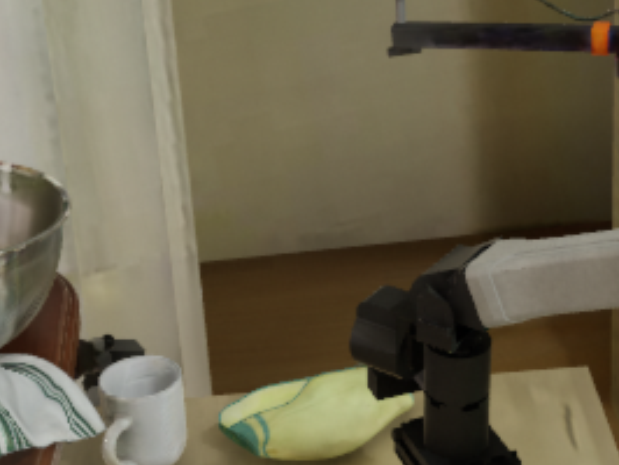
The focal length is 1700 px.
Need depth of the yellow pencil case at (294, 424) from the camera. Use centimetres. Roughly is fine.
169
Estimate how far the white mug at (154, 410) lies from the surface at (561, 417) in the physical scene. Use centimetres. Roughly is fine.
42
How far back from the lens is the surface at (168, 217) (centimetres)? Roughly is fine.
304
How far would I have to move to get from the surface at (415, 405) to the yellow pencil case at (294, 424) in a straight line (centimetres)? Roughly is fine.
16
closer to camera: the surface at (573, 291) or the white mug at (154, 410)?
surface at (573, 291)
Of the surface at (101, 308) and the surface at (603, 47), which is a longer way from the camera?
surface at (101, 308)
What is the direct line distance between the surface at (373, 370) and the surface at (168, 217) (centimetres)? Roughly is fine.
154
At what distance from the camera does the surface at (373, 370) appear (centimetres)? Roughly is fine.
153
